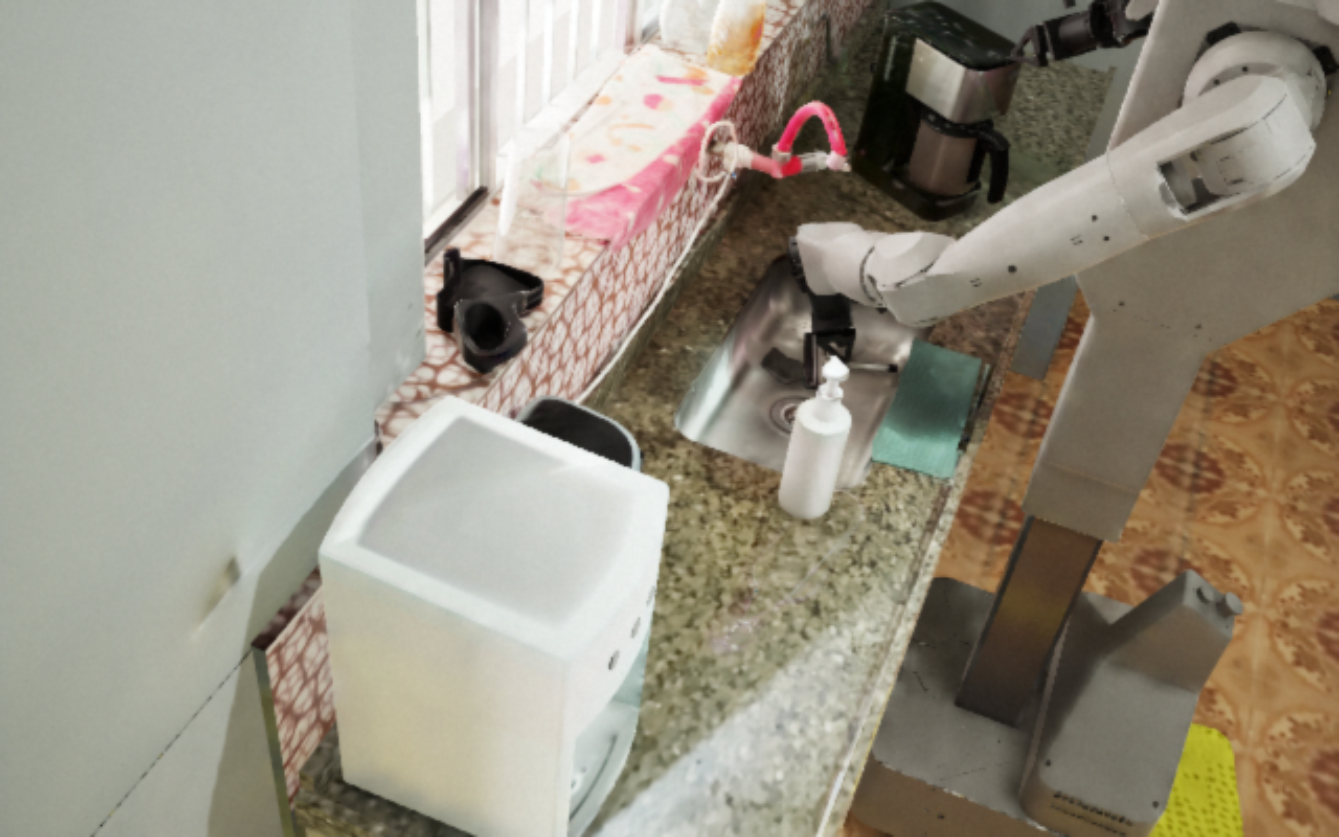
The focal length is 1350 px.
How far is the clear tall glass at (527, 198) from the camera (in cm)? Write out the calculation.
Actual size ≈ 8.2 cm
Opposite edges: (502, 196), (566, 203)
Size in pixels = √((566 - 502)² + (203 - 196)²) = 64 px
Depth = focal length × actual size / size in pixels = 1350 × 8.2 / 64 = 173.0 cm
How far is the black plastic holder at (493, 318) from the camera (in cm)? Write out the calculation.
Actual size ≈ 12.5 cm
Opposite edges: (435, 298), (527, 330)
Size in pixels = √((527 - 435)² + (330 - 298)²) = 97 px
Depth = focal length × actual size / size in pixels = 1350 × 12.5 / 97 = 174.0 cm
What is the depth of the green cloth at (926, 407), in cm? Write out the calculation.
Actual size ≈ 11.4 cm
Opposite edges: (893, 399), (966, 418)
Size in pixels = √((966 - 893)² + (418 - 399)²) = 75 px
Depth = focal length × actual size / size in pixels = 1350 × 11.4 / 75 = 205.2 cm
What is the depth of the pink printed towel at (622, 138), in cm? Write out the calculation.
Actual size ≈ 18.5 cm
Opposite edges: (581, 115), (688, 175)
Size in pixels = √((688 - 581)² + (175 - 115)²) = 123 px
Depth = focal length × actual size / size in pixels = 1350 × 18.5 / 123 = 203.0 cm
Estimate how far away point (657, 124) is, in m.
2.073
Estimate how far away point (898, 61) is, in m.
2.412
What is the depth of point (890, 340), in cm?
239.3
